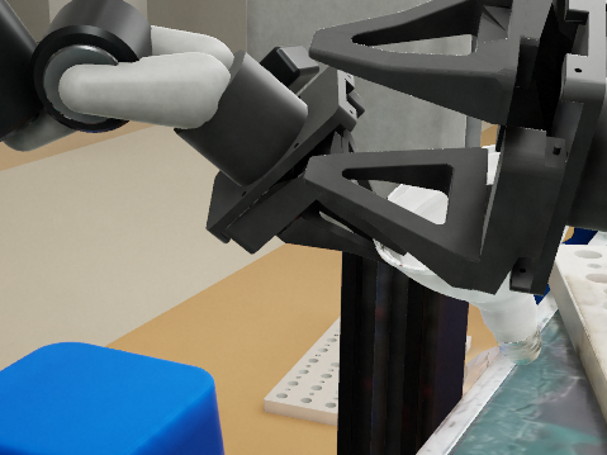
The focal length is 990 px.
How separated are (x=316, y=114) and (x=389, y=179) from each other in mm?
111

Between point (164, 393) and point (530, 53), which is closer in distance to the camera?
point (530, 53)

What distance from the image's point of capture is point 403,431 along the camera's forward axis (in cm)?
95.2

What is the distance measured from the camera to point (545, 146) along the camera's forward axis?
346 mm

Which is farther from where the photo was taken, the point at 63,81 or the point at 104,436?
the point at 104,436

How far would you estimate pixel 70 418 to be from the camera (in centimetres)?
125.6

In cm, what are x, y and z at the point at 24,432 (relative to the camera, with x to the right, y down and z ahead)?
(-34.4, 25.4, 122.1)

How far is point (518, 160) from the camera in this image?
1.122 ft

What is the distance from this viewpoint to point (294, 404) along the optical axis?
90.51 inches

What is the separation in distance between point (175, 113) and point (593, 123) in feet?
0.77

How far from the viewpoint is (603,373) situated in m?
0.72

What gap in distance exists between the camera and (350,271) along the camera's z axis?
3.064ft

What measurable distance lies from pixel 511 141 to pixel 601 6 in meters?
0.06

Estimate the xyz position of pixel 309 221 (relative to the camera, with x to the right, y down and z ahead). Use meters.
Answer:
(0.003, -0.003, 0.528)

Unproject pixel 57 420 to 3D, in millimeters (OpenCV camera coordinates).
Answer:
(-311, 244, 1252)

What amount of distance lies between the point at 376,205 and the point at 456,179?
0.04 meters

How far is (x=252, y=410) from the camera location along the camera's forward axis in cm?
234.4

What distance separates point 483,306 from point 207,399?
828 mm

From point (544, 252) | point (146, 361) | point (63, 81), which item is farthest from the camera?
point (146, 361)

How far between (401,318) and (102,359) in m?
0.63

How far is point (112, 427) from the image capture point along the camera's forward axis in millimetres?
1235

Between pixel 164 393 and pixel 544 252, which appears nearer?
pixel 544 252

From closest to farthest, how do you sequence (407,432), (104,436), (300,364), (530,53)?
(530,53), (407,432), (104,436), (300,364)
